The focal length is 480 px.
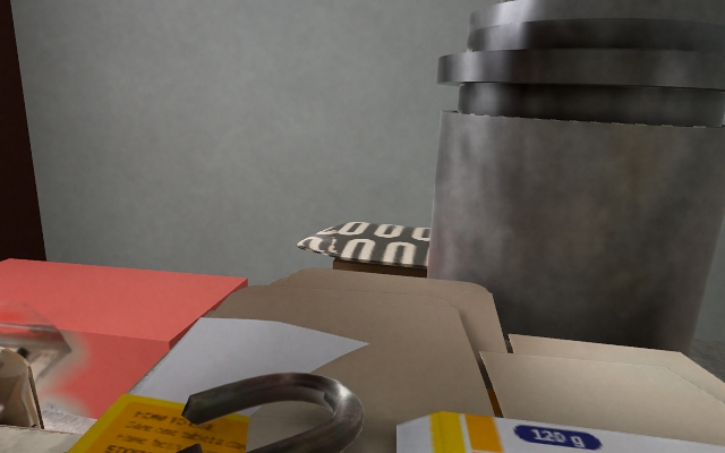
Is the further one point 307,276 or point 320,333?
point 307,276

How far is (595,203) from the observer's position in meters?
0.22

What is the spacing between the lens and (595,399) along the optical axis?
0.464 ft

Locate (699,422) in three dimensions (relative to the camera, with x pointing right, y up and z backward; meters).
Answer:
(0.094, -0.055, -0.133)

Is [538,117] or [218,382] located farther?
[538,117]

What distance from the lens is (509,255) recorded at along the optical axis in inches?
9.39

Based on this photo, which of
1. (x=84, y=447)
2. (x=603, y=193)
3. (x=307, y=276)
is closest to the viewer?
(x=84, y=447)

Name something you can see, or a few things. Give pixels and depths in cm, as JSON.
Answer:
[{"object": "gray padlock", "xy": [347, 400], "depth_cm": 11.4}]

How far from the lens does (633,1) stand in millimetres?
204

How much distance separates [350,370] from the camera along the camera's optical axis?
0.15 meters

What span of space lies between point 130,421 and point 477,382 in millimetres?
97

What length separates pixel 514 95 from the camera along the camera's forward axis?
0.766 ft

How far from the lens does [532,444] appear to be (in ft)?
0.38

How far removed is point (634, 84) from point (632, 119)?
2.1 centimetres

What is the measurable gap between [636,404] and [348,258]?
0.95 meters

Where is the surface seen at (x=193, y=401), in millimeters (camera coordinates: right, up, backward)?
(-40, -41, -111)

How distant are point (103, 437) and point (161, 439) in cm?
1.3

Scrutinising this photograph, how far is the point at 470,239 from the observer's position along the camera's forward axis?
0.25 metres
